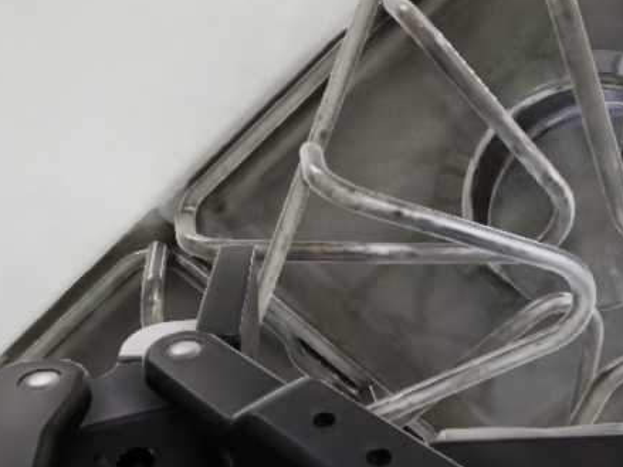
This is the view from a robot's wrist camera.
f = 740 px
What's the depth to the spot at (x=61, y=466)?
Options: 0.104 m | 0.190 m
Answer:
0.104 m
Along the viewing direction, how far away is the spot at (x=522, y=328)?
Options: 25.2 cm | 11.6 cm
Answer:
25.2 cm
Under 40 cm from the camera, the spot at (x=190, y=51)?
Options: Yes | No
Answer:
Yes
